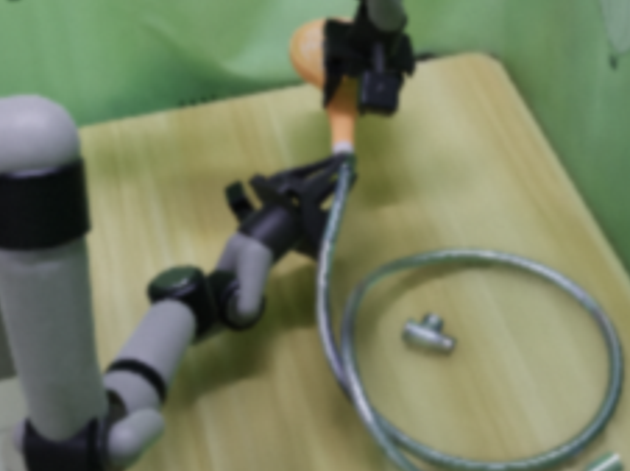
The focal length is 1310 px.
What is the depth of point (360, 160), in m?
1.670
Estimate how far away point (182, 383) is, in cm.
142.0
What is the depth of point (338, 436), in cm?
133.9
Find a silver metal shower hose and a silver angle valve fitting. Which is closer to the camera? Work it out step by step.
Silver metal shower hose: pixel (372, 419), depth ~ 125.7 cm
Silver angle valve fitting: pixel (427, 335), depth ~ 139.9 cm
Depths: 125.7 < 139.9
Answer: silver metal shower hose
